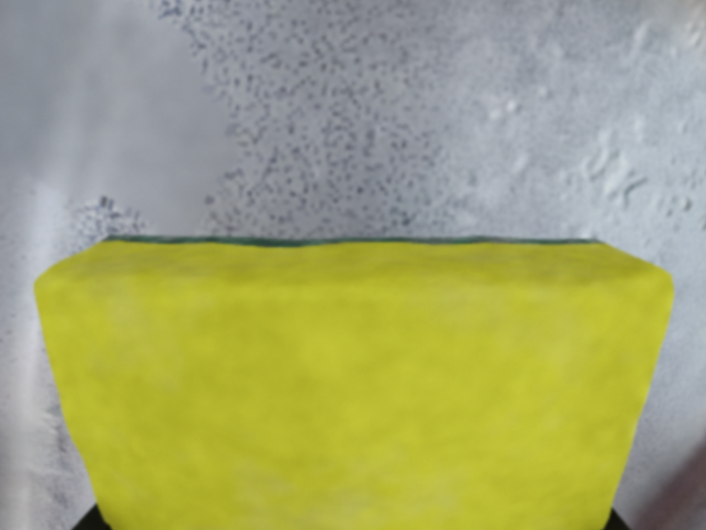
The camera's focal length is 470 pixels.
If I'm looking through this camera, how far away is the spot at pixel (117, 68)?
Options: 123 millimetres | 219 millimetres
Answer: 123 millimetres
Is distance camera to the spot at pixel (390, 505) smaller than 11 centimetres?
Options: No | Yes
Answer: Yes
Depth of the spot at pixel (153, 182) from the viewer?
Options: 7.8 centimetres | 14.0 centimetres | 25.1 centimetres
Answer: 14.0 centimetres
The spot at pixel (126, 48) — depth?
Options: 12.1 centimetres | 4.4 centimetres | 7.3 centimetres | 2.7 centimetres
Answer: 12.1 centimetres
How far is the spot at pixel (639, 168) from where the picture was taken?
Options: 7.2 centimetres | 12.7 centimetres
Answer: 12.7 centimetres
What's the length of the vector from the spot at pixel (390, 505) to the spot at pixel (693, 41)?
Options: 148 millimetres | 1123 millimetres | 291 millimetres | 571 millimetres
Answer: 148 millimetres
